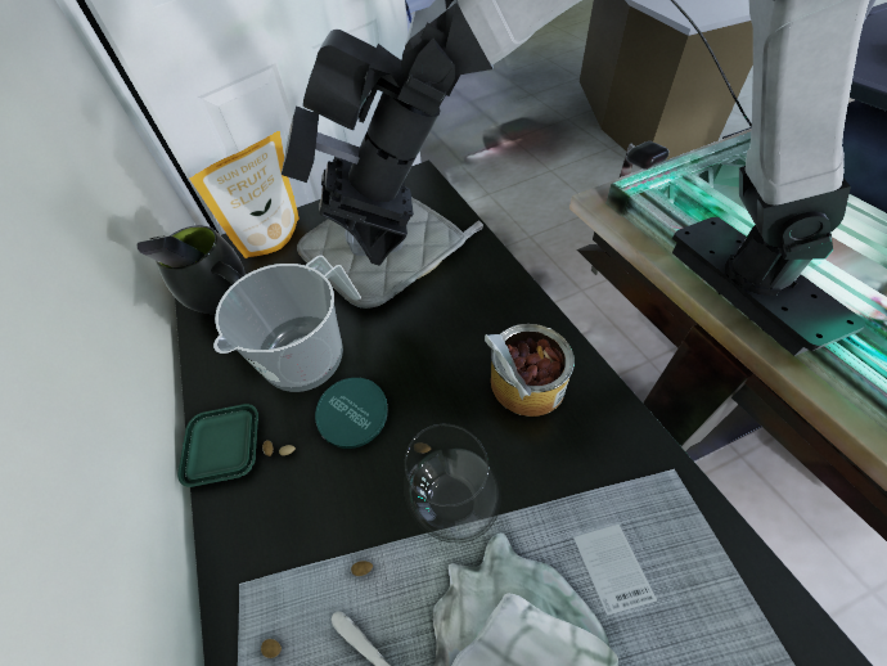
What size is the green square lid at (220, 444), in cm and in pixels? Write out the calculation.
Real size ≈ 9.2 cm
Edges: (181, 452), (256, 438)
Size in pixels = √((256 − 181)² + (452 − 438)²) = 76 px
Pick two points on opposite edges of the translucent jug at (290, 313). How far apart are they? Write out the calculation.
Real size ≈ 15.6 cm
Edges: (257, 369), (324, 258)
Size in pixels = √((324 − 257)² + (369 − 258)²) = 130 px
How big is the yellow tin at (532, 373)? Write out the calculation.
Real size ≈ 10.3 cm
Edges: (526, 324), (538, 416)
Size in pixels = √((538 − 526)² + (416 − 324)²) = 93 px
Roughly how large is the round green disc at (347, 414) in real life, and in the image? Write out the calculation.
Real size ≈ 8.7 cm
Edges: (318, 429), (385, 396)
Size in pixels = √((385 − 318)² + (429 − 396)²) = 75 px
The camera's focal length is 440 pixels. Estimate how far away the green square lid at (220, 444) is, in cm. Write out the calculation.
Depth = focal length × real size / size in pixels = 440 × 9.2 / 76 = 53.3 cm
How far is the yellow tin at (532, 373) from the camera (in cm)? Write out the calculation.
Depth = focal length × real size / size in pixels = 440 × 10.3 / 93 = 48.7 cm
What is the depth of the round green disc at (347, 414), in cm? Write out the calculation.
Depth = focal length × real size / size in pixels = 440 × 8.7 / 75 = 51.0 cm
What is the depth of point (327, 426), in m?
0.520
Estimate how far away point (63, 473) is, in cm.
33.8
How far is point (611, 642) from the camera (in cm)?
36.8
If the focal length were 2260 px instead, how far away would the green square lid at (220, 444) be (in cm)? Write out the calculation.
Depth = focal length × real size / size in pixels = 2260 × 9.2 / 76 = 273.6 cm
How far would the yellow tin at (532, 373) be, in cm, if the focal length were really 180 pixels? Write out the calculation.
Depth = focal length × real size / size in pixels = 180 × 10.3 / 93 = 19.9 cm
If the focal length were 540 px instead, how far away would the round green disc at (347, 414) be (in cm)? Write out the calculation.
Depth = focal length × real size / size in pixels = 540 × 8.7 / 75 = 62.6 cm
